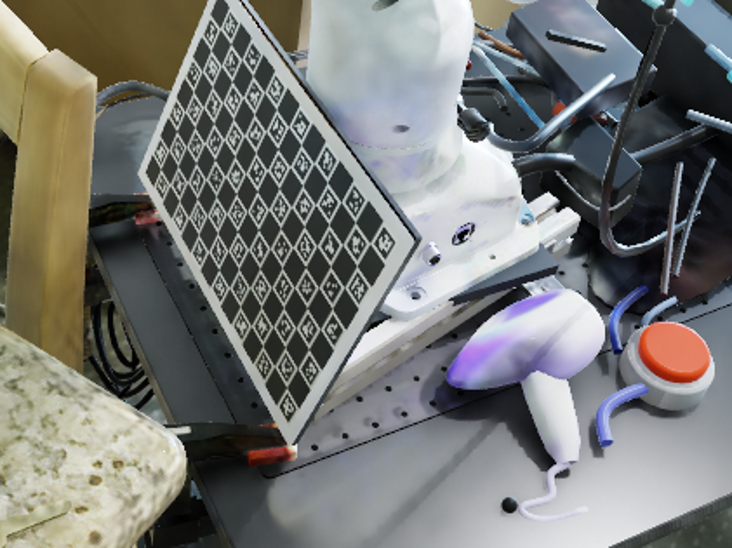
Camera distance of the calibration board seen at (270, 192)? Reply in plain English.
Somewhere near 0.794 m.
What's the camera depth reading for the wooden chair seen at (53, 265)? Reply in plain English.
0.691 m.
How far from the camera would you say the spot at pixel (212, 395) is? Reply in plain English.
It's roughly 0.832 m from the lens.
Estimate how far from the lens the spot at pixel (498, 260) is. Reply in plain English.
I'd estimate 0.885 m.
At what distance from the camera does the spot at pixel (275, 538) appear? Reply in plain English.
Depth: 0.758 m.
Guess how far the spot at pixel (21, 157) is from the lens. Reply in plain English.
Depth: 0.657 m.
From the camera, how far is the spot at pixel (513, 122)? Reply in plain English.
The depth is 1.101 m.
